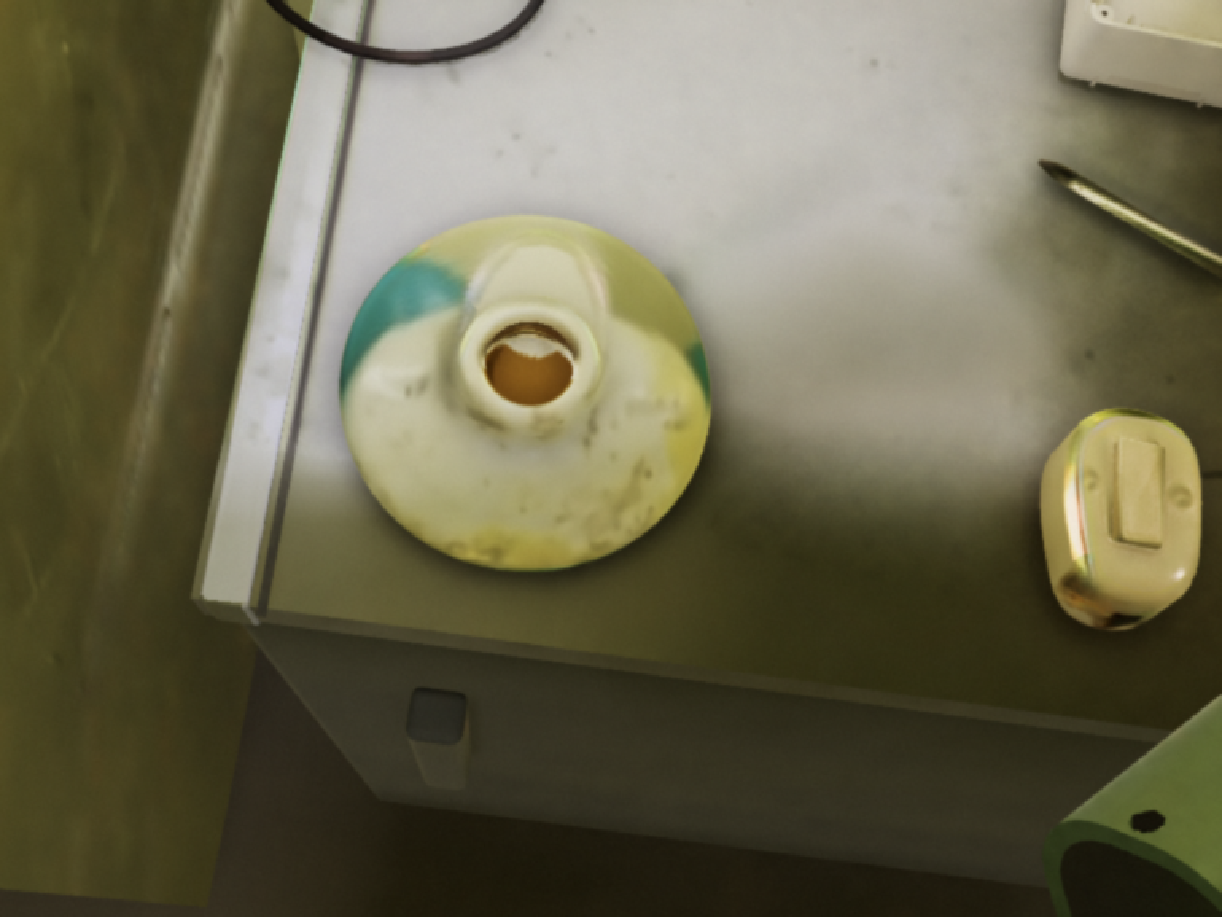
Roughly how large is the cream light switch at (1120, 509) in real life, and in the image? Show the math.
Real size ≈ 6.6 cm
Opposite edges: (1120, 407), (1120, 630)
Apparent size = 630 − 407 = 223 px
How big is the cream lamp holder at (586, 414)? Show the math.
Real size ≈ 11.3 cm
Opposite edges: (339, 393), (711, 393)
Apparent size = 711 − 339 = 372 px
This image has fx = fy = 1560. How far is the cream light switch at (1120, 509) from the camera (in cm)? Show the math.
Depth = focal length × real size / apparent size = 1560 × 6.6 / 223 = 46.2 cm
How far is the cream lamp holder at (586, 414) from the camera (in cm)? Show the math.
Depth = focal length × real size / apparent size = 1560 × 11.3 / 372 = 47.4 cm
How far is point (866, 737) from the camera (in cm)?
57.2
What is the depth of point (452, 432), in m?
0.463
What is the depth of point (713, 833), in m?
1.085
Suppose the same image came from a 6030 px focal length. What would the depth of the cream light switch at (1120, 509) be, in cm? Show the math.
Depth = focal length × real size / apparent size = 6030 × 6.6 / 223 = 178.5 cm
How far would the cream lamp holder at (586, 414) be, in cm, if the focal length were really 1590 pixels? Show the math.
Depth = focal length × real size / apparent size = 1590 × 11.3 / 372 = 48.3 cm
